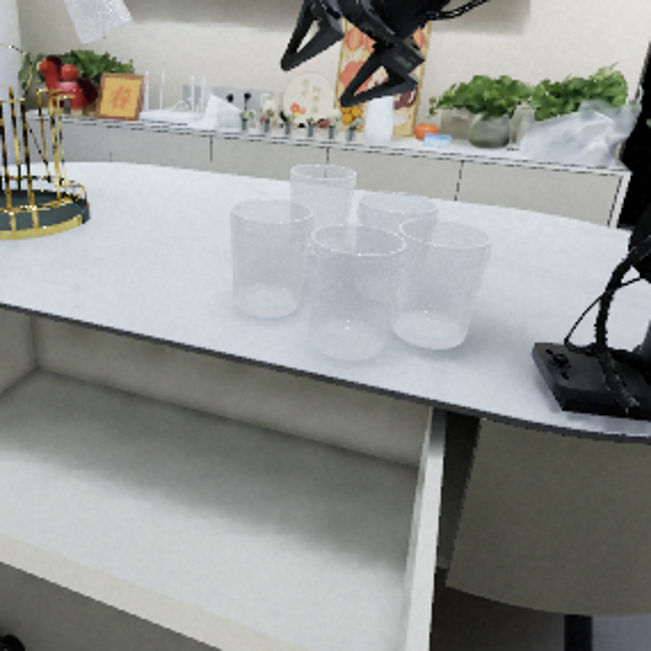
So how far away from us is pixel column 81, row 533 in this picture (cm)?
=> 52.5
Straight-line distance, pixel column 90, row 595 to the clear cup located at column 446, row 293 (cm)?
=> 35.0
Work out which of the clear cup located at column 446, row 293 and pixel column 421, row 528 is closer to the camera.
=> pixel column 421, row 528
